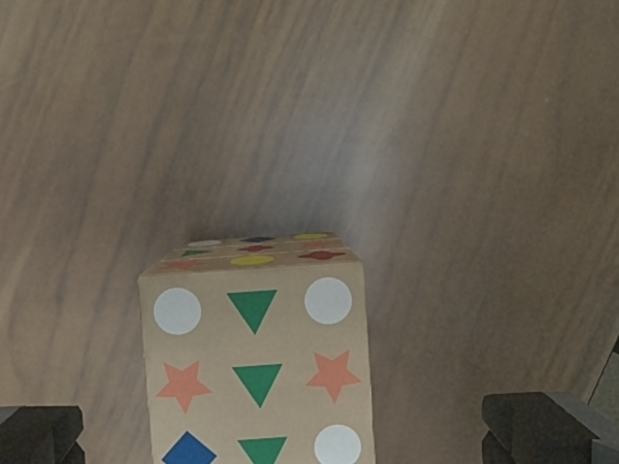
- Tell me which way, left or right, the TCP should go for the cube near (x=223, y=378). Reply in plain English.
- In the photo, the cube near (x=223, y=378) is found to the left of the gripper.
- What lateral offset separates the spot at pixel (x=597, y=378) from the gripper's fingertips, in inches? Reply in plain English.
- Taken left-right from the claw, the spot at pixel (x=597, y=378) is located 5 inches right.
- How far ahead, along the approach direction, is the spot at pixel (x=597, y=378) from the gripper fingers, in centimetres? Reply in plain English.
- Looking down the gripper's axis, the fingertips are behind the spot at pixel (x=597, y=378) by 8 centimetres.
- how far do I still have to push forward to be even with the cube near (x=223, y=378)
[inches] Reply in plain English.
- Looking down the gripper's axis, the fingertips are behind the cube near (x=223, y=378) by 1 inch.
